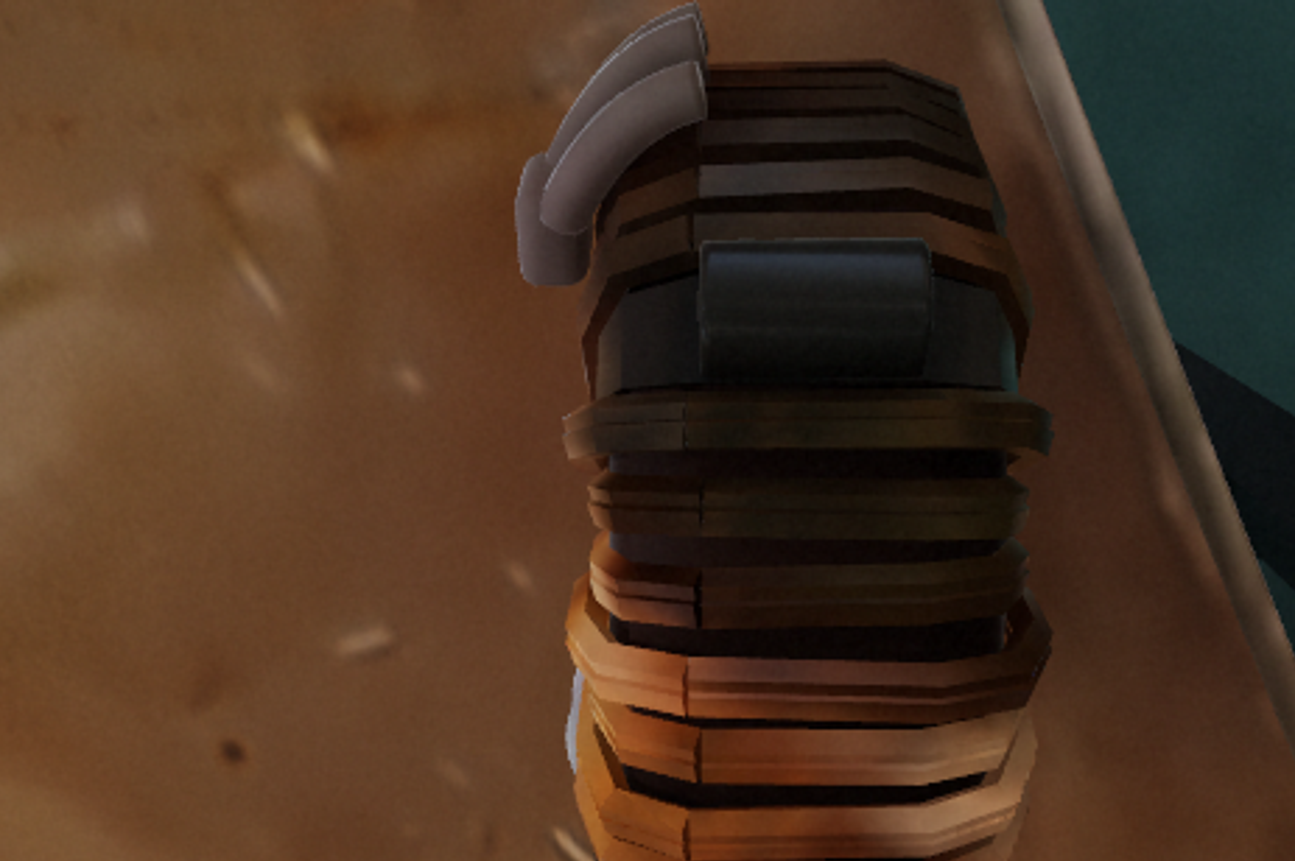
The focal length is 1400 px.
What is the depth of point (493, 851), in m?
0.270
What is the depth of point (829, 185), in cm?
13.9
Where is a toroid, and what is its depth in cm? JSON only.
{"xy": [823, 493], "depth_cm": 12.8}
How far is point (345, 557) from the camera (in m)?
0.256
